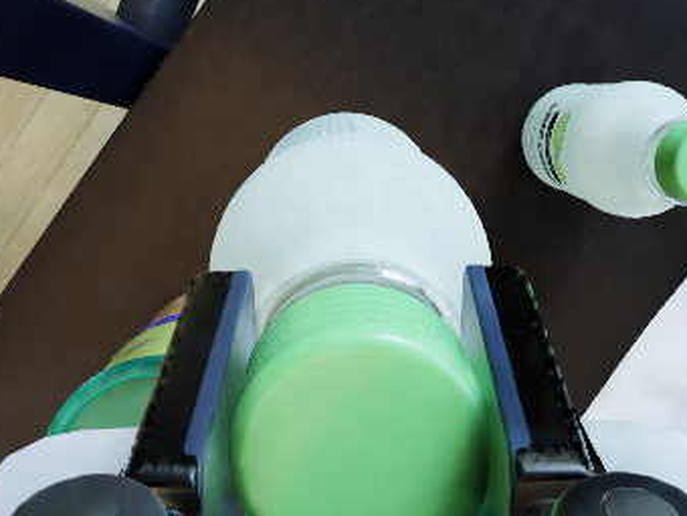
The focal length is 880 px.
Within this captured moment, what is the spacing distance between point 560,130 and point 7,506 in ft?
0.951

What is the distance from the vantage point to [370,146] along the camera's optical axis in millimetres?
142

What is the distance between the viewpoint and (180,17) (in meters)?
0.446

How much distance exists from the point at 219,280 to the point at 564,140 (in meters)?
0.246

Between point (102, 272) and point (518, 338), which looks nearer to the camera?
point (518, 338)

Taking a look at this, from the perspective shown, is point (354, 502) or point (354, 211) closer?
point (354, 502)

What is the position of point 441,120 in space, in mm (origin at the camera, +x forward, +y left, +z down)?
(405, -46, -64)

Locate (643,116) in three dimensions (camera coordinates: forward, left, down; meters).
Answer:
(0.290, -0.100, -0.047)

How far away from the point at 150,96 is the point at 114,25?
0.135ft

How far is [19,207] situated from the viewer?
1.157 meters

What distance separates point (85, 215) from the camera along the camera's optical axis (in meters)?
0.414

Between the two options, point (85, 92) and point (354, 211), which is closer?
point (354, 211)

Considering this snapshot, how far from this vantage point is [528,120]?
0.391 metres

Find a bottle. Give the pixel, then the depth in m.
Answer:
(574, 142), 0.309 m

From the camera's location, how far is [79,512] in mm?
62

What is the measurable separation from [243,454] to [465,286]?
33 mm

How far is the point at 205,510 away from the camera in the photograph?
72 millimetres

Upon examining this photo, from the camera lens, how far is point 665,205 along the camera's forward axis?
30.5 cm
